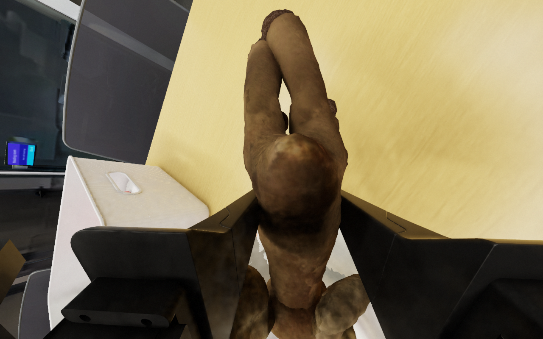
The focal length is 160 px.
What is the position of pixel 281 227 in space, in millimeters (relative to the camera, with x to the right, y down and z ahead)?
(5, 30, 84)

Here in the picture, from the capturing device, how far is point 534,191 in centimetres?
14.0

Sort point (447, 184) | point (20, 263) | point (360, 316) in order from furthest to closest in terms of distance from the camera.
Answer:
1. point (447, 184)
2. point (360, 316)
3. point (20, 263)

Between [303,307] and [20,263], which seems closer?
[20,263]

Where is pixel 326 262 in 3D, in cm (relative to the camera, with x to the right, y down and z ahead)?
(3.4, 5.9, 10.3)

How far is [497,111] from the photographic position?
153 millimetres

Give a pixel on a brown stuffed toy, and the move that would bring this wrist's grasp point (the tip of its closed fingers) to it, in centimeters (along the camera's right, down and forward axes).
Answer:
[287, 184], offset (-1.0, -1.3, -5.5)

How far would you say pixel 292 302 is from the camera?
0.337 ft

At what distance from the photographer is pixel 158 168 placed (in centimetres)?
45.2

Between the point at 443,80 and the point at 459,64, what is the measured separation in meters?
0.02

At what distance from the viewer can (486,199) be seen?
0.506 ft

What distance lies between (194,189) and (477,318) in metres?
0.42

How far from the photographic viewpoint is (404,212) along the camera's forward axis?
18.5cm

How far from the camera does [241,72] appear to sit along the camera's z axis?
32.2 cm

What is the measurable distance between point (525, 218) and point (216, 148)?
1.329ft

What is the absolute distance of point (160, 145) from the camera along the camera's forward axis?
47.3 centimetres

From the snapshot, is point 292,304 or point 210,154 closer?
point 292,304

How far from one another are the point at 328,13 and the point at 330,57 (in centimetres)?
6.6
